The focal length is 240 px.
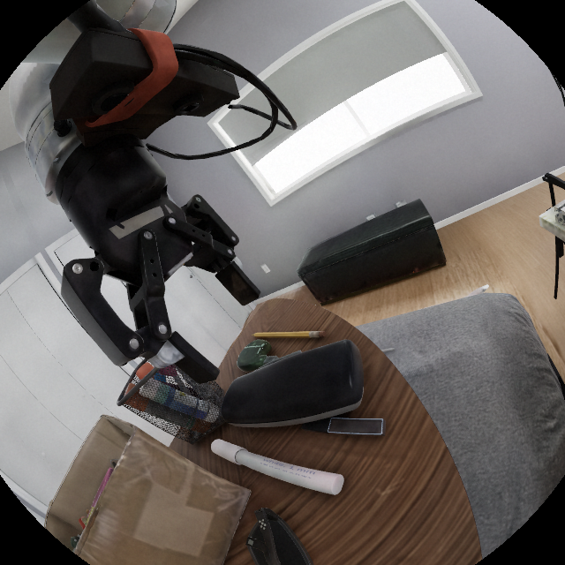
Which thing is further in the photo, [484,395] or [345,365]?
[484,395]

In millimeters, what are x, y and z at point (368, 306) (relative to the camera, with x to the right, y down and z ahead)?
(652, 184, 1698)

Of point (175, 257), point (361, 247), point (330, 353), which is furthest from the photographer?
point (361, 247)

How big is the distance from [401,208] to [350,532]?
6.461ft

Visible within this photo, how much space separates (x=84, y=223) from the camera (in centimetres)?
10.2

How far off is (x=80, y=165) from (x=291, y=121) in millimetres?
159

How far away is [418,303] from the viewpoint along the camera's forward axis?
4.524 feet

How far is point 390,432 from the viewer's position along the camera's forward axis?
4.80 inches

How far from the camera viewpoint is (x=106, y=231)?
10.7 cm

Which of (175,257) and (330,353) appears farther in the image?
(330,353)

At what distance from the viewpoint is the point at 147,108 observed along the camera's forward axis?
9.6cm

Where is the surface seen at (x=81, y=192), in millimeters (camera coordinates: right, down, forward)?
(-116, -52, 94)

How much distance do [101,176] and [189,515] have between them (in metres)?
0.223

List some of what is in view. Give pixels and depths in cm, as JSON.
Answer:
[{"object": "pen holder", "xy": [217, 423], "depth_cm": 23.5}, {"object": "white cylinder", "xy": [305, 476], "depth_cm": 11.7}, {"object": "yellow thin stick", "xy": [255, 335], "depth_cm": 36.7}]

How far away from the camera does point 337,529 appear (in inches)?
3.24

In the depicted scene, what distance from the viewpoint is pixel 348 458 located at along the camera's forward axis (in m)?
0.125

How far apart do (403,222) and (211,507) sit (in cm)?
172.5

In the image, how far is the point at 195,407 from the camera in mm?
224
